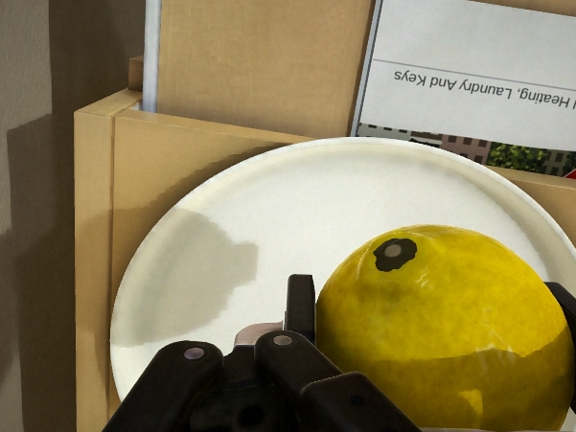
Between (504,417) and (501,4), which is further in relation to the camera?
(501,4)

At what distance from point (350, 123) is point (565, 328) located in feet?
0.623

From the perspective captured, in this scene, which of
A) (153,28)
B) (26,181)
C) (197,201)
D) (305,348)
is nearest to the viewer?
(305,348)

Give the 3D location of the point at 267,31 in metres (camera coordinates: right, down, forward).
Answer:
(-0.010, -0.097, 0.286)

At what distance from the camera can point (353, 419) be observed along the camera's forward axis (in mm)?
86

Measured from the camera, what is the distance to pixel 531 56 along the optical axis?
0.277 m

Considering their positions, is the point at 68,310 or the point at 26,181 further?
the point at 68,310

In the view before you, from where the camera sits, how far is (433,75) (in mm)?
284

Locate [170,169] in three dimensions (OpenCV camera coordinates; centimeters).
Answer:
(-6.1, -2.4, 28.1)

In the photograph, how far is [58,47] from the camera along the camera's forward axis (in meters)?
0.445

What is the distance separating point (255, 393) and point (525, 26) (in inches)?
9.54

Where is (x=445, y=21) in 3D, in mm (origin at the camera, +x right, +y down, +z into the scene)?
(79, -98, 274)

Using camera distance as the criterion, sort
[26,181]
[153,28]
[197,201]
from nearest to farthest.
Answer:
[197,201] < [153,28] < [26,181]

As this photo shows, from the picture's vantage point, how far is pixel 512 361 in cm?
11.9

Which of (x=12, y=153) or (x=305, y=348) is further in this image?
(x=12, y=153)

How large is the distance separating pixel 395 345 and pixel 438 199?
0.530 feet

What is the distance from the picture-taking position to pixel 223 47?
0.291 m

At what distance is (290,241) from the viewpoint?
0.931ft

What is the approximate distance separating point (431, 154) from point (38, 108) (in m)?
0.320

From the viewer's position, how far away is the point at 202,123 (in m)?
0.284

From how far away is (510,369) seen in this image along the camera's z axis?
0.119m

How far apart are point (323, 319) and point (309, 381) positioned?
0.119ft

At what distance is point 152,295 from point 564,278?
0.714ft
